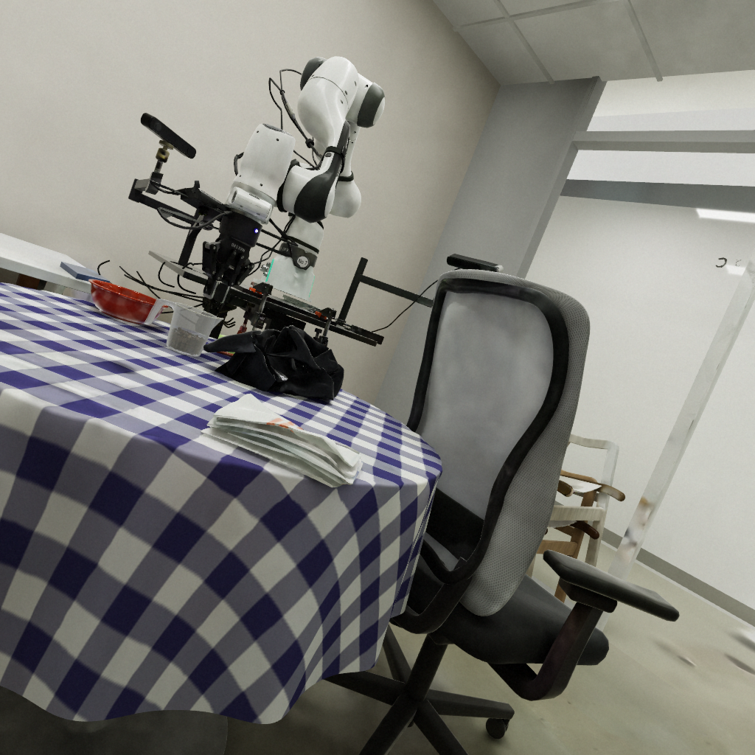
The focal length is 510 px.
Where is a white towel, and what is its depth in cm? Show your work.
Pixel: (323, 460)
Endpoints: (218, 409), (360, 470)
Size in pixels = sqrt((360 - 218)^2 + (470 - 409)^2) = 155 px
True size ≈ 18.4 cm
Depth = focal length * true size / size in pixels = 510 * 18.4 / 155 = 60.5 cm
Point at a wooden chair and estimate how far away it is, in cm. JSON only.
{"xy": [571, 512], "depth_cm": 213.3}
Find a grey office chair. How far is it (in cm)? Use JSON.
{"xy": [478, 554], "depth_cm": 91.6}
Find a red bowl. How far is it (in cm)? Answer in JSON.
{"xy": [120, 298], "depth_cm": 104.9}
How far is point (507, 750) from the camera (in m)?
1.372
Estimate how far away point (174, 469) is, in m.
0.499
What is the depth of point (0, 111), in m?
1.769
